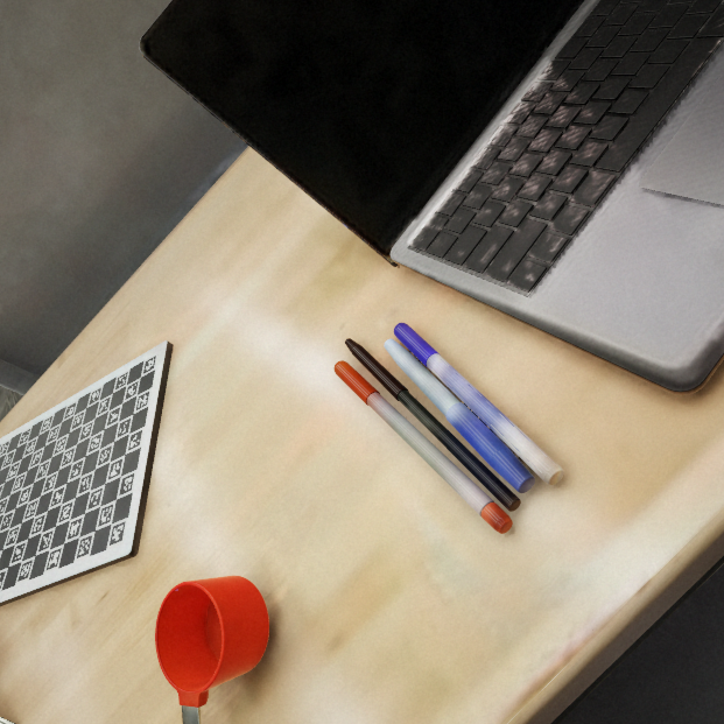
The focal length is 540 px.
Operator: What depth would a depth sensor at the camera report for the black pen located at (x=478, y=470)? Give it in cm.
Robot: roughly 26.4 cm
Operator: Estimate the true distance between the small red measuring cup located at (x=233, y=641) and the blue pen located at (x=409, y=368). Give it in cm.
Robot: roughly 17.0 cm
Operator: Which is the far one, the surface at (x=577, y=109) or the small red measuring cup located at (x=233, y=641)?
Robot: the surface at (x=577, y=109)
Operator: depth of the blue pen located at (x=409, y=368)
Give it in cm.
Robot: roughly 31.6 cm
